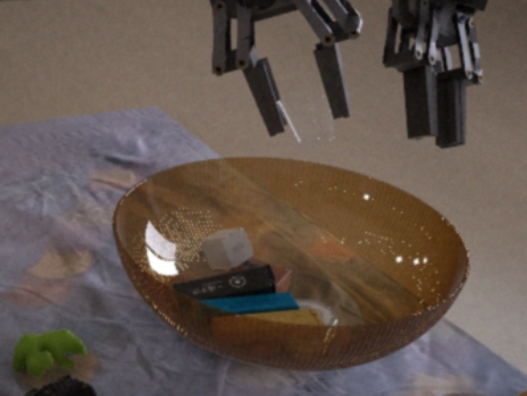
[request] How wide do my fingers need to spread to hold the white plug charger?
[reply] The white plug charger: about 3.1 cm.
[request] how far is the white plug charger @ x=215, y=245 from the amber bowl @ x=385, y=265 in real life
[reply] 14.4 cm
